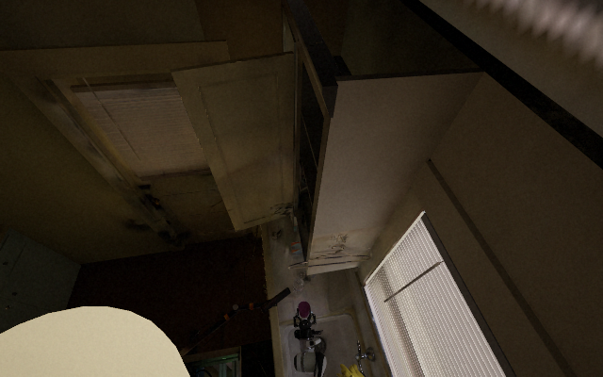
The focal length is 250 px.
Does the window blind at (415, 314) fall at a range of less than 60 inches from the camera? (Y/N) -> Y
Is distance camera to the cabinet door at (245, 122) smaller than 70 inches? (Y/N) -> Y
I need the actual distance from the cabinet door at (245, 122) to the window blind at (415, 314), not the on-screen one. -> 38.5 inches
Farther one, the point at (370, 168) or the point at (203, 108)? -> the point at (203, 108)
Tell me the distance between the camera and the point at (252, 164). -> 46.9 inches
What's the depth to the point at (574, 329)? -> 17.0 inches
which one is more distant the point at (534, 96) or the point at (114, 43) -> the point at (114, 43)
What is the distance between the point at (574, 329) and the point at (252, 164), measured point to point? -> 43.2 inches
